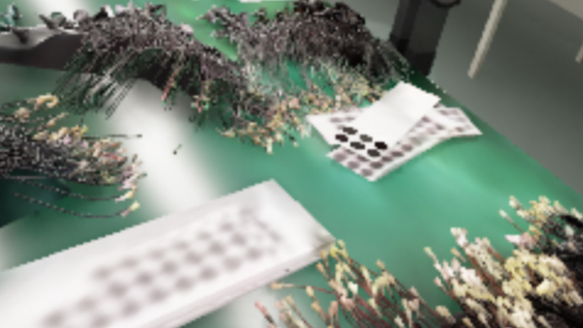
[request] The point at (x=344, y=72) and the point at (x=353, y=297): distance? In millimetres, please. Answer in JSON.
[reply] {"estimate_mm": 608}
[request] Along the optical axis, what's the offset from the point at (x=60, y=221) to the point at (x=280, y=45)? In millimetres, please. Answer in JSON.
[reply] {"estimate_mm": 431}
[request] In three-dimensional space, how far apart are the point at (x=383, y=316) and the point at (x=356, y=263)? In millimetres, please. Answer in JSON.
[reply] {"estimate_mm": 88}
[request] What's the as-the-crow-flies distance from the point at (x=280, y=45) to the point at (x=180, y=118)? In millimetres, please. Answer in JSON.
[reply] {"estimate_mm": 305}
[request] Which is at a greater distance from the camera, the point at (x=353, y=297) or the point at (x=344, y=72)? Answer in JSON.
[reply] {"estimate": "point at (x=344, y=72)"}
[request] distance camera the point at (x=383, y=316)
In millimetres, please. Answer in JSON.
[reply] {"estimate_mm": 660}
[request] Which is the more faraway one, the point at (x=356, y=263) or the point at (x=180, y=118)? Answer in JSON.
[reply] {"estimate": "point at (x=180, y=118)"}
